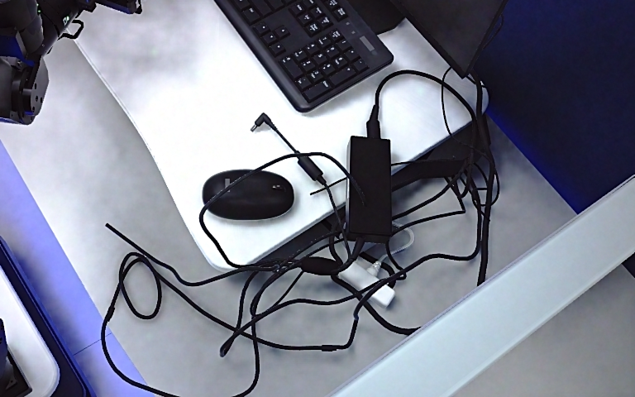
Seen from the camera, the black power cable at (309, 167) lies at a depth of 738 mm.
From the lens, point (426, 313) is about 751 mm away.
The range from the camera to point (197, 120) is 766 mm.
